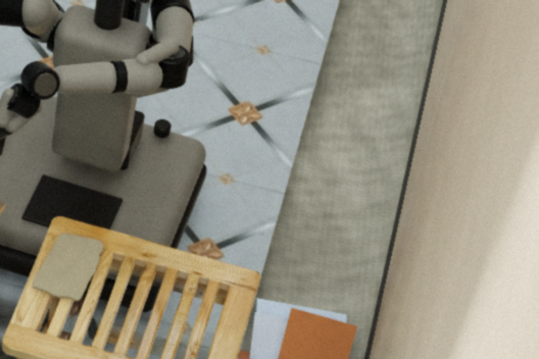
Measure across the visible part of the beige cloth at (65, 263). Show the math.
True size ≈ 10.7 cm
Opposite edges: (48, 255), (91, 276)
Size in pixels = √((91 - 48)² + (276 - 255)²) = 48 px
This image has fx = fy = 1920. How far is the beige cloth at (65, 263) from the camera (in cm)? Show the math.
Distance from the camera = focal length · true size / size in pixels = 1920 · 10.7 / 48 = 428.0 cm
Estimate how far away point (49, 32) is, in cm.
416.3
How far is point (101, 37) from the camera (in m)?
4.110
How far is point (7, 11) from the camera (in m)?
4.048
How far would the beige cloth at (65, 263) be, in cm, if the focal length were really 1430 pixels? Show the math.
Distance from the camera = focal length · true size / size in pixels = 1430 · 10.7 / 48 = 318.8 cm
